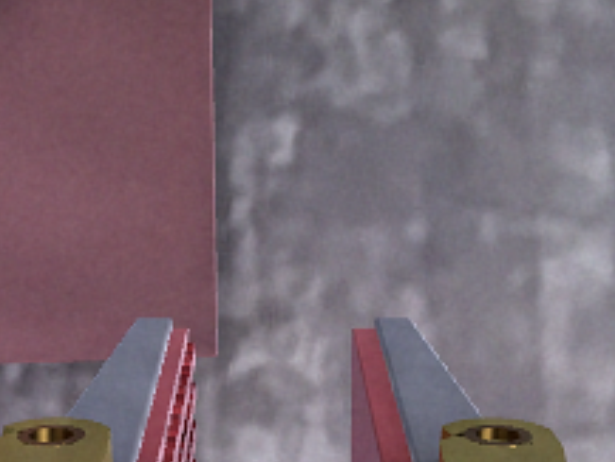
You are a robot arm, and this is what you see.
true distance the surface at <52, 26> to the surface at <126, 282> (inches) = 2
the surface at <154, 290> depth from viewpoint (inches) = 12
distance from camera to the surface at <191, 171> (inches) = 12
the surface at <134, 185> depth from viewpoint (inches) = 12
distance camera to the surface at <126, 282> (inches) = 12
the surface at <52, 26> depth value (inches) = 12
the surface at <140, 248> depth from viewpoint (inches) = 12
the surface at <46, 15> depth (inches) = 12
